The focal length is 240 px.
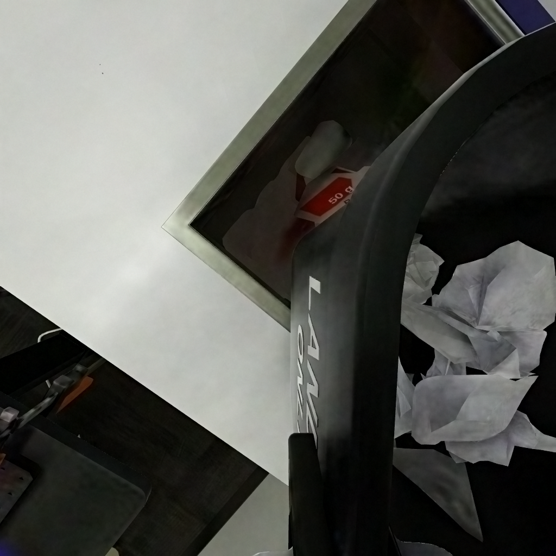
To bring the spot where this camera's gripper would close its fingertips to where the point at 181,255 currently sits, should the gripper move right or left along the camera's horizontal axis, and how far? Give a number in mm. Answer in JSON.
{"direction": "left", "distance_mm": 103}

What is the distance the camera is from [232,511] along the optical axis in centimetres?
110.4

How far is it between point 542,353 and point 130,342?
0.291m

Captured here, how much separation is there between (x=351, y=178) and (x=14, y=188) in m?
0.423

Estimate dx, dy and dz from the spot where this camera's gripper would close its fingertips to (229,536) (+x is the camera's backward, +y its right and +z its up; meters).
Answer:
(-0.944, -0.216, -1.023)

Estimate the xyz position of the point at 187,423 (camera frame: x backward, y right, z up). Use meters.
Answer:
(-1.136, -0.422, -0.680)

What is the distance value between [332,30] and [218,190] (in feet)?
0.560

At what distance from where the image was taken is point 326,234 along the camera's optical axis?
0.074 metres

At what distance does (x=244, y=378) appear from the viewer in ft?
0.800

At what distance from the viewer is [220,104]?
0.706 feet

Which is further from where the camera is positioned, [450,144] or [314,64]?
[314,64]

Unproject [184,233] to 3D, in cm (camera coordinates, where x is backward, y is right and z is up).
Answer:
(-22.3, -8.6, 4.1)

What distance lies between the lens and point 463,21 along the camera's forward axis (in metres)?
0.231

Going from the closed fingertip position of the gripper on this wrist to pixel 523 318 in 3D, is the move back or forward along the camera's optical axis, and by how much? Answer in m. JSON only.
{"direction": "forward", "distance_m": 0.034}

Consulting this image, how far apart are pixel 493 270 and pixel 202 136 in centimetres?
23.1

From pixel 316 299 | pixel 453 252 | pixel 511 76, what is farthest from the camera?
pixel 453 252

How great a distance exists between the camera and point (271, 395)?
9.75 inches

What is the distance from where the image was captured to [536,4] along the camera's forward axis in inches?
8.76

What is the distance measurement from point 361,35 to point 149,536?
1.910 m

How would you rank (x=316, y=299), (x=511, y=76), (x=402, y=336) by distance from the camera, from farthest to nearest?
1. (x=402, y=336)
2. (x=316, y=299)
3. (x=511, y=76)

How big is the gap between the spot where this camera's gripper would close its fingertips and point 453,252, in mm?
153

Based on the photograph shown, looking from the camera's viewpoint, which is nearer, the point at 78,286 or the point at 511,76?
the point at 511,76

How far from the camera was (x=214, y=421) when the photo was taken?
0.809 feet

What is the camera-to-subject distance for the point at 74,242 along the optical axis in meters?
0.219

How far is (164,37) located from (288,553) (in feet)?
1.041

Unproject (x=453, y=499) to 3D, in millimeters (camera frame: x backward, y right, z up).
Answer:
(-129, 93, -118)

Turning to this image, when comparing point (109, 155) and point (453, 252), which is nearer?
point (453, 252)
